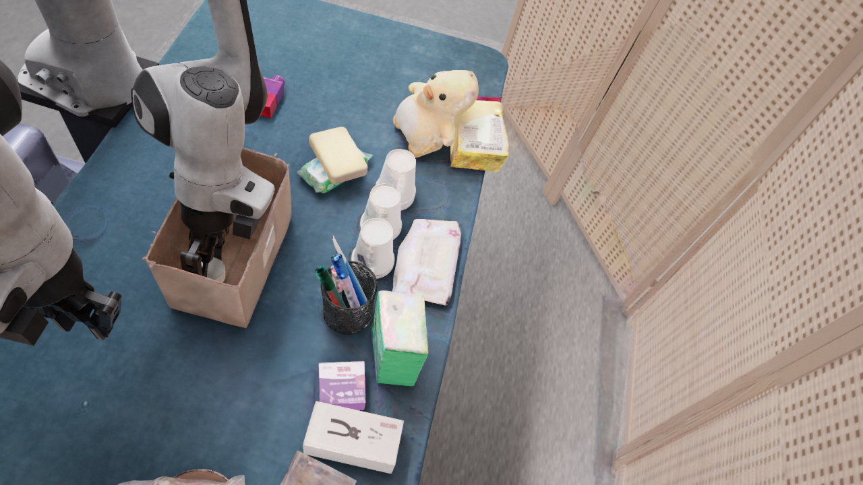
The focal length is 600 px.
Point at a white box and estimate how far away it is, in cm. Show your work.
Position in the image: (346, 428)
Opposite edges: (308, 427), (398, 447)
Size in pixels = sqrt((398 - 308)^2 + (447 - 427)^2) = 92 px
True size ≈ 12.9 cm
Depth = focal length * true size / size in pixels = 600 * 12.9 / 92 = 84.1 cm
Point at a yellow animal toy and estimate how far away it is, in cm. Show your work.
Position in the image: (434, 119)
Opposite edges: (409, 95), (458, 121)
Size in pixels = sqrt((458 - 409)^2 + (121 - 95)^2) = 55 px
True size ≈ 10.8 cm
Depth = focal length * true size / size in pixels = 600 * 10.8 / 55 = 117.8 cm
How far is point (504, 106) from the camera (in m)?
2.280
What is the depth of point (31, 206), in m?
0.512
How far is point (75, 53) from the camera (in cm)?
103.1
